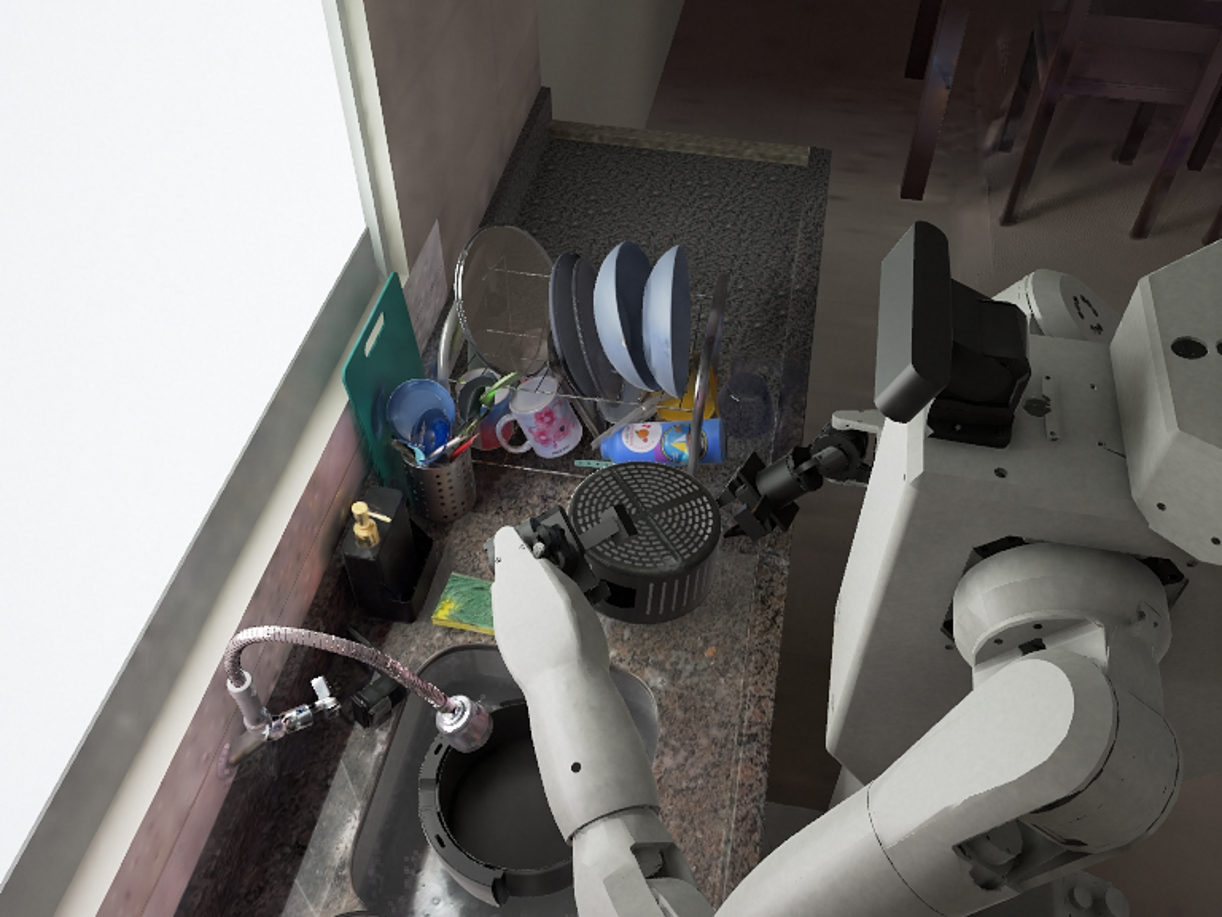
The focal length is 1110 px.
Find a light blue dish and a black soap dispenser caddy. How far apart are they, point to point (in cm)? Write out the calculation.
Light blue dish: pixel (667, 290), depth ≈ 143.6 cm
Black soap dispenser caddy: pixel (373, 551), depth ≈ 140.7 cm
Gap across the image ≈ 50.1 cm
Depth gap = 143.6 - 140.7 = 2.9 cm
Distance = √(gap across the image² + depth gap²) = √(50.1² + 2.9²) = 50.2 cm
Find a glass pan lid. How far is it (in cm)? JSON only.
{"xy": [495, 323], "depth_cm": 155.5}
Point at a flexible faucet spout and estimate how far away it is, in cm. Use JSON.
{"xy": [457, 715], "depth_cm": 116.5}
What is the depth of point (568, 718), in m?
1.075
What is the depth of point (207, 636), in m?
1.204
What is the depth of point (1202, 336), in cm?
78.3
